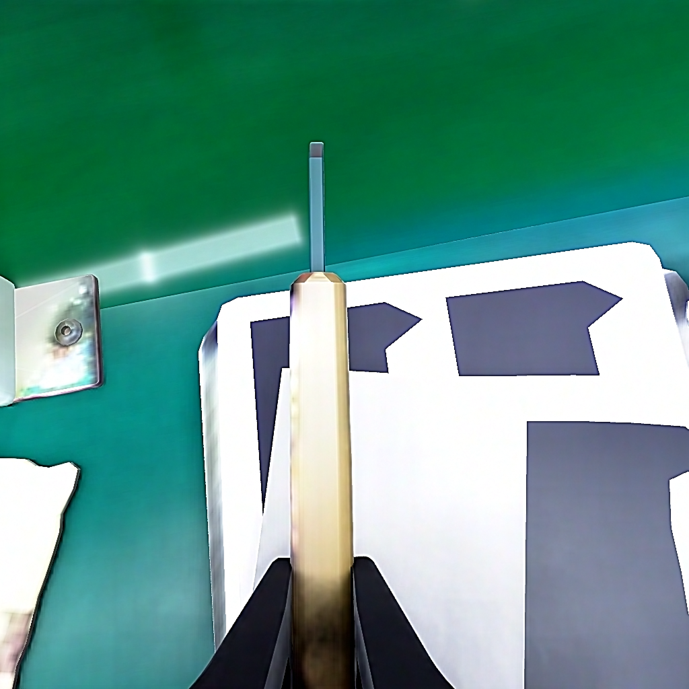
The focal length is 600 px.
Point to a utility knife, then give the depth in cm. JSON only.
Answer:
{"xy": [313, 624], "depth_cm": 9.4}

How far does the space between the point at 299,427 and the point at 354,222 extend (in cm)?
13.6

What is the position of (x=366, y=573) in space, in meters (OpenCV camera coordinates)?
(0.003, 0.035, 0.093)

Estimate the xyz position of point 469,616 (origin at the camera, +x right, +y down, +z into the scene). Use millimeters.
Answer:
(30, 65, 144)

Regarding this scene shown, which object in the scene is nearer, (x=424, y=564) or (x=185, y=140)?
(x=424, y=564)

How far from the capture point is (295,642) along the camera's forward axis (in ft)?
0.310

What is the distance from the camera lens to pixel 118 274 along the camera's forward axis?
0.731 ft

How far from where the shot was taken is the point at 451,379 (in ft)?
0.527

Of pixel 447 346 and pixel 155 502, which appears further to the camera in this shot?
pixel 155 502

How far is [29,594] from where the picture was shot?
0.191m

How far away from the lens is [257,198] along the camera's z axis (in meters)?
0.226

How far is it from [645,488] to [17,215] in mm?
235

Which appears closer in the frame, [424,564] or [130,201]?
[424,564]

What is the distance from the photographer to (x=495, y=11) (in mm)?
237

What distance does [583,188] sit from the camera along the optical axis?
214mm

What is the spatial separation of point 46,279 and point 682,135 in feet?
0.782

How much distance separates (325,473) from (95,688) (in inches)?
5.70

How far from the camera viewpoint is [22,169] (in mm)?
239
